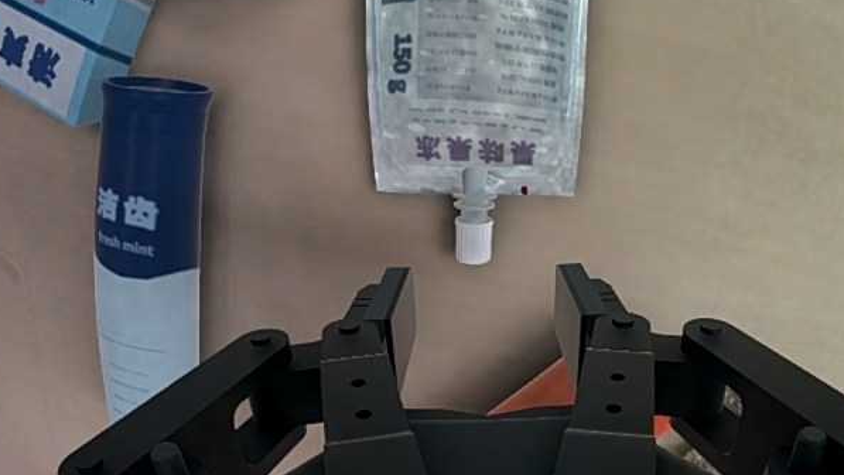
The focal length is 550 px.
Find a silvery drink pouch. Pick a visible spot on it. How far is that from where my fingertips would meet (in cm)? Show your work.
Where the fingertips would meet: at (485, 304), depth ~ 15.4 cm
Silvery drink pouch: at (511, 64), depth ~ 18.7 cm
Ahead = object depth - fingertip depth = 18.7 - 15.4 = 3.3 cm
Right of the fingertips ~ 1.0 cm
Down from the fingertips ~ -7.7 cm
Distance = sqrt(ahead**2 + right**2 + down**2) = sqrt(3.3**2 + 1.0**2 + (-7.7)**2) = 8.4 cm
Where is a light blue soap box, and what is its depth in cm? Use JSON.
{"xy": [95, 33], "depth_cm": 17.7}
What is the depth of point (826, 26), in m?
0.202
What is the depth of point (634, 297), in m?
0.234
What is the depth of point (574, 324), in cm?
12.7
